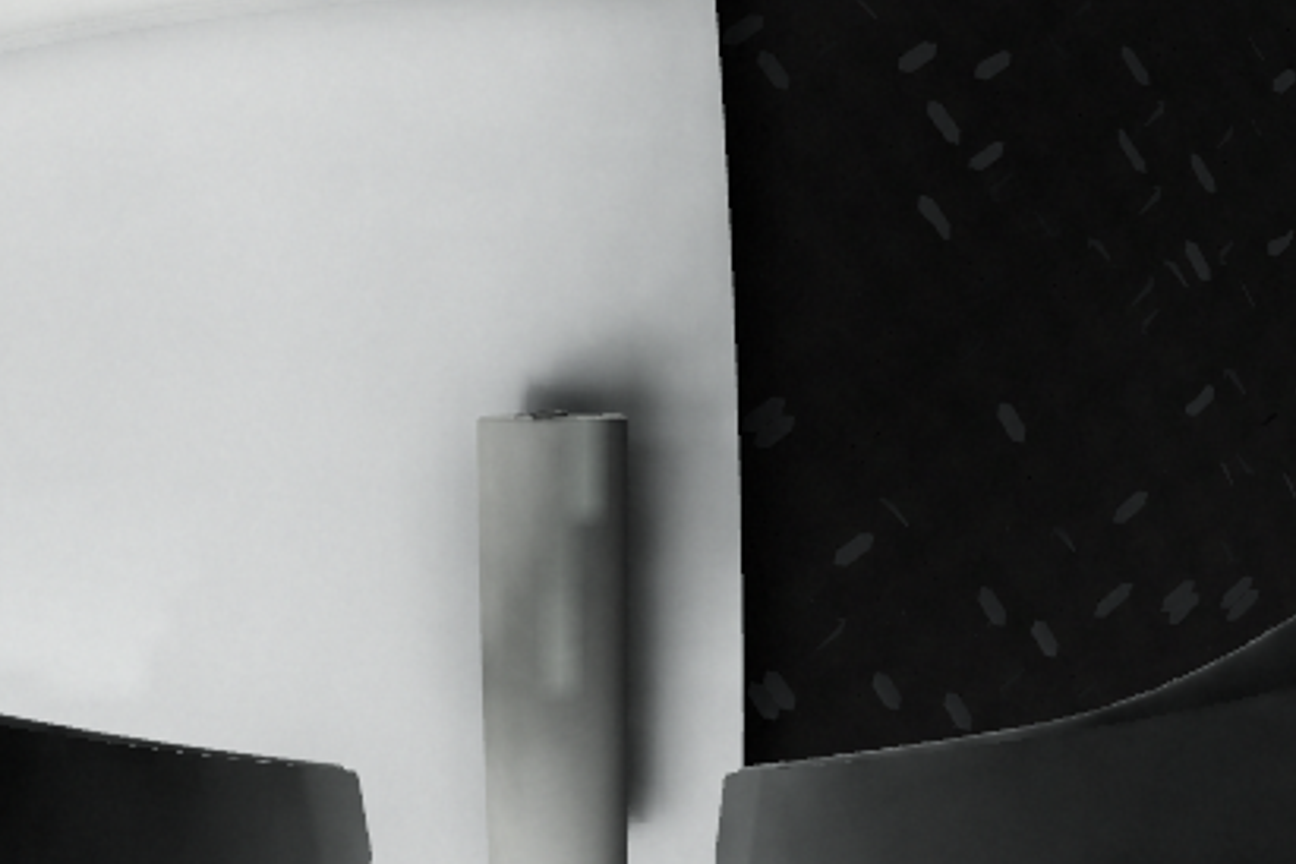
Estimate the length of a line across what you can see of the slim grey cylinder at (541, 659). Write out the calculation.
Actual size ≈ 1.4 cm
Edges: (483, 659), (627, 659)
Size in the image = 627 - 483 = 144 px
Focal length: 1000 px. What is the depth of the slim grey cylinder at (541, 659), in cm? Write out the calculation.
Depth = focal length × actual size / size in the image = 1000 × 1.4 / 144 = 9.7 cm
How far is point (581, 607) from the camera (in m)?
0.092
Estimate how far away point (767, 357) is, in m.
0.114
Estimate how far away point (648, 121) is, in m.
0.106
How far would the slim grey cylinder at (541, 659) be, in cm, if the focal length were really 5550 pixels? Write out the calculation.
Depth = focal length × actual size / size in the image = 5550 × 1.4 / 144 = 54.0 cm
